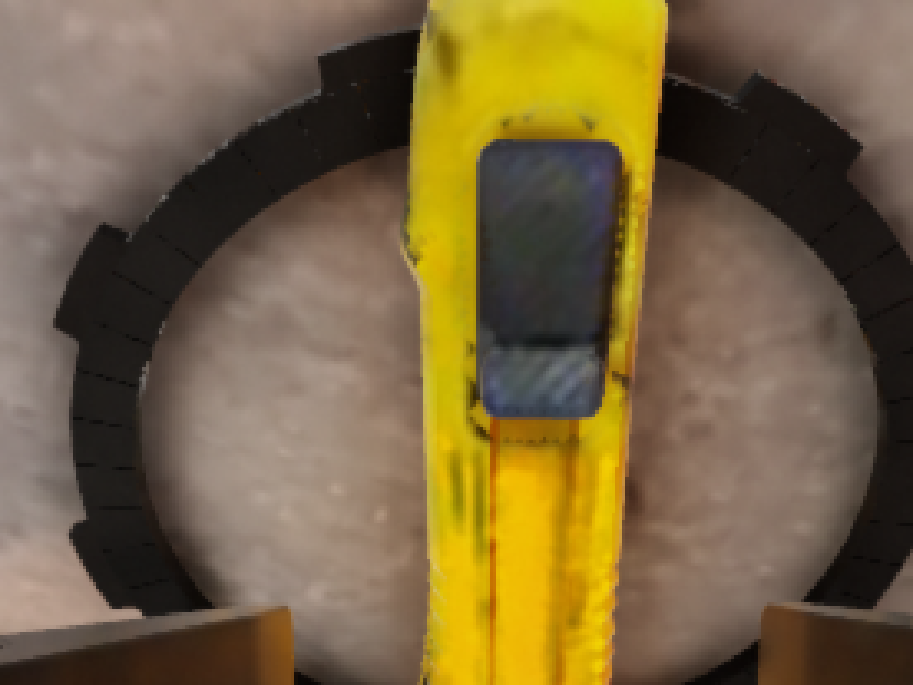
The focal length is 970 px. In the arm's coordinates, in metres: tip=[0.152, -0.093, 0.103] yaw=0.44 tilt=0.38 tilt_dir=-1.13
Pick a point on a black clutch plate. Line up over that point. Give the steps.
Black clutch plate: at (97, 296)
Going straight down, the gripper lands at: (520, 515)
Offset right in the image ≈ -0.050 m
Offset up in the image ≈ 0.023 m
Image right, in the arm's axes = (cos(yaw), sin(yaw)) = (cos(0.44), sin(0.44)) = (0.905, 0.426)
Image up, in the arm's axes = (-sin(yaw), cos(yaw)) = (-0.426, 0.905)
Move = offset right × image right + offset up × image up = -0.050 × (0.905, 0.426) + 0.023 × (-0.426, 0.905) = (-0.055, 0.000) m
New position = tip + move = (0.152, -0.093) + (-0.055, 0.000) = (0.097, -0.093) m
Length of the move = √((-0.055)² + 0.000²) = 0.055 m
Lined up before the move (within 0.02 m)? 0.055 ≥ 0.02, so no
